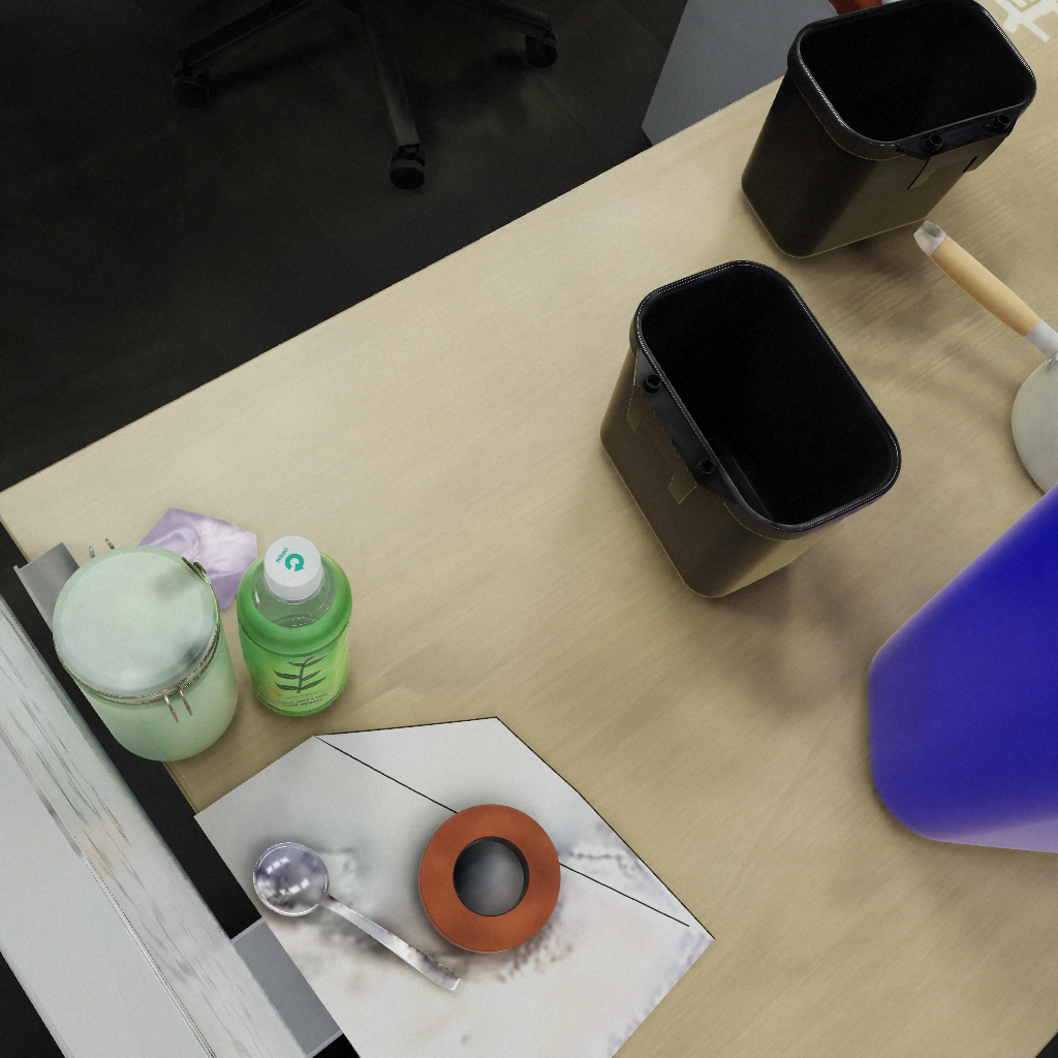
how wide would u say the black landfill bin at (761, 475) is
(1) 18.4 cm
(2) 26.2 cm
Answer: (1)
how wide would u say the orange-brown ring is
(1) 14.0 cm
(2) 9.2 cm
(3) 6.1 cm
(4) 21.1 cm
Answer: (2)
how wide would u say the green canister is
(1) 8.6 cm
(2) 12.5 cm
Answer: (1)
